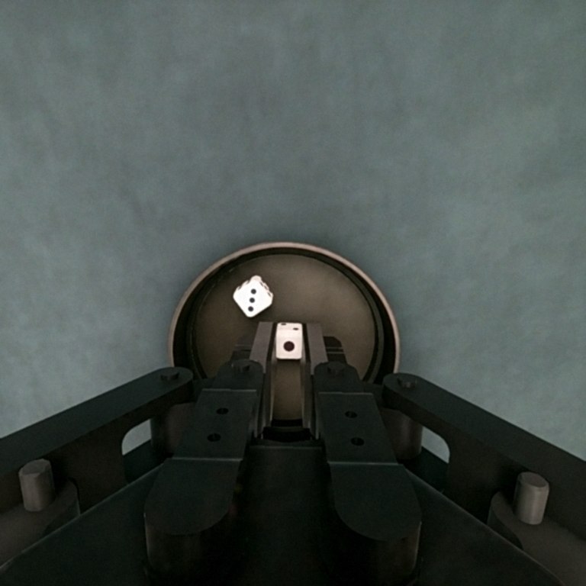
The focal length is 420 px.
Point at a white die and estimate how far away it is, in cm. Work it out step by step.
Position in the image: (246, 297)
Opposite edges: (239, 306), (266, 286)
Span in the image = sqrt((266 - 239)**2 + (306 - 286)**2) = 34 px
True span ~ 1.3 cm
Depth = focal length * true span / span in the image = 420 * 1.3 / 34 = 16.1 cm
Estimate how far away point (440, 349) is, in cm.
17.0
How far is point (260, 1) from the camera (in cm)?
13.8
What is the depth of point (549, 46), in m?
0.14
